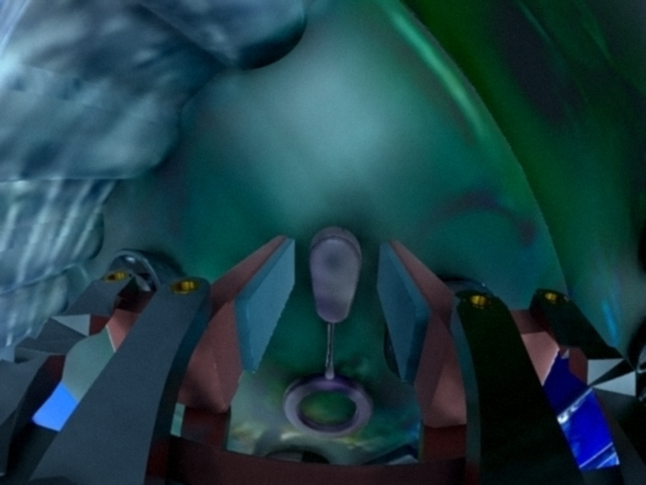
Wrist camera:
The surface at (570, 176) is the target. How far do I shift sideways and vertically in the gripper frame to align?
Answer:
Right: 12.9 cm, then up: 4.5 cm.
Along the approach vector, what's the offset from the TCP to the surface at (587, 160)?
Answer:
Approximately 1.5 cm.
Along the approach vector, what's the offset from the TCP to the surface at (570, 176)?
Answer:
Approximately 1.5 cm.
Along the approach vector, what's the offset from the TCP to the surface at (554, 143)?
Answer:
Approximately 1.4 cm.
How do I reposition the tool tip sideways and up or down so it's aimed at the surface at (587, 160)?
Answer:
Right: 14.5 cm, then up: 5.6 cm.
